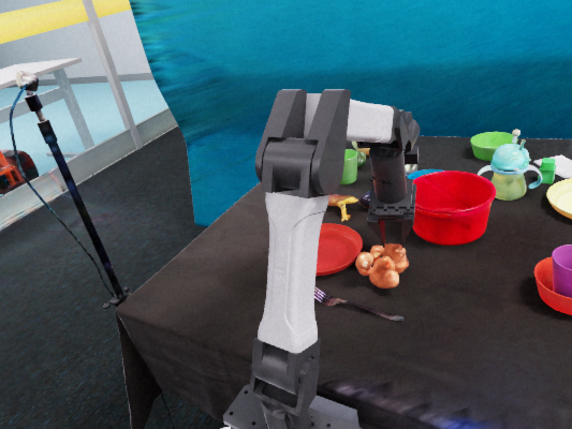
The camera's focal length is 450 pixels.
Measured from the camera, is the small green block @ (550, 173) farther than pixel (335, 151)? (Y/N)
Y
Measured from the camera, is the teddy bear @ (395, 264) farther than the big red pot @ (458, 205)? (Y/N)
N
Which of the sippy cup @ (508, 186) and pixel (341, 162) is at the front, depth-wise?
pixel (341, 162)
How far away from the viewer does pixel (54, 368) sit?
approx. 1613 mm
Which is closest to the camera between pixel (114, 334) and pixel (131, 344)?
pixel (131, 344)
